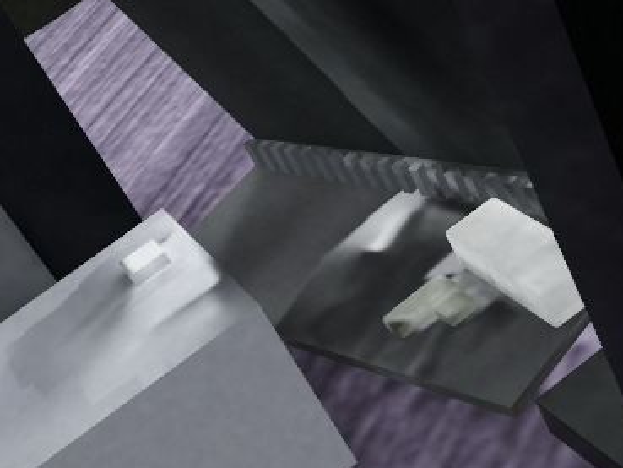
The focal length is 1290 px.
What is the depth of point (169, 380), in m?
0.781
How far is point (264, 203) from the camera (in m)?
1.148
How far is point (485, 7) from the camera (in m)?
0.517
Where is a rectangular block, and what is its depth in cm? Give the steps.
Location: (524, 277)
Edges: (500, 290), (543, 226)
Span in pixels = √((543 - 500)² + (290 - 226)²) = 77 px
Physical span ≈ 5.3 cm
Distance = focal length × physical span / span in pixels = 1290 × 5.3 / 77 = 88.8 cm
